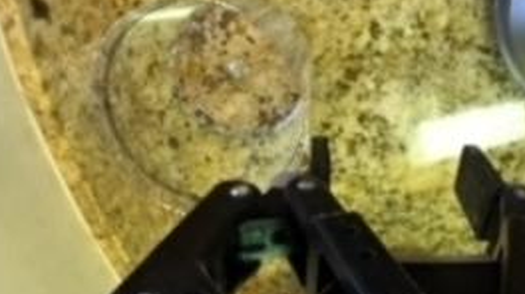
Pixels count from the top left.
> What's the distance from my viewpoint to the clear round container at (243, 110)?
13.1 inches
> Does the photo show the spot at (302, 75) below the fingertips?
no
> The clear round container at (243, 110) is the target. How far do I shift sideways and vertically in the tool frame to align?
left 3.7 inches / down 1.4 inches
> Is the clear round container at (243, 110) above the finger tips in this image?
yes
